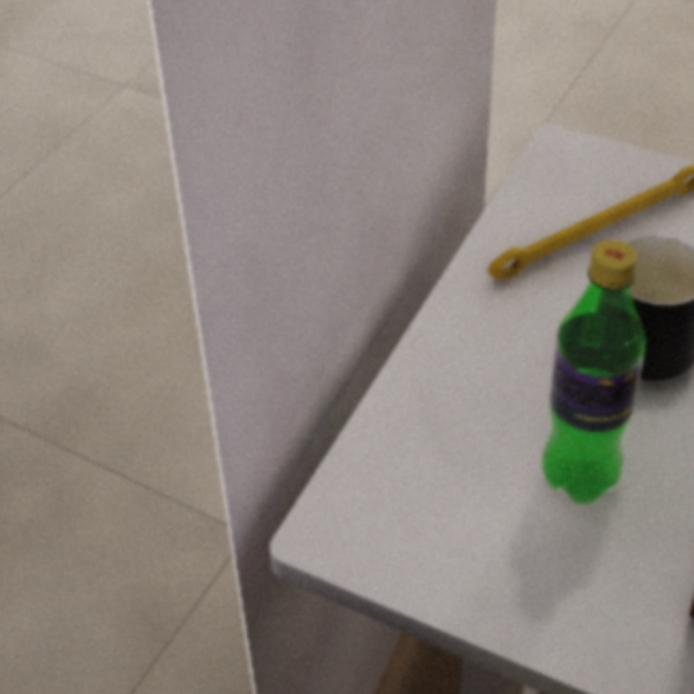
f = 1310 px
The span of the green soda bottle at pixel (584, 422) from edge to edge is 60 millimeters.
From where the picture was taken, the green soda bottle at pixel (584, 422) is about 937 millimeters away.
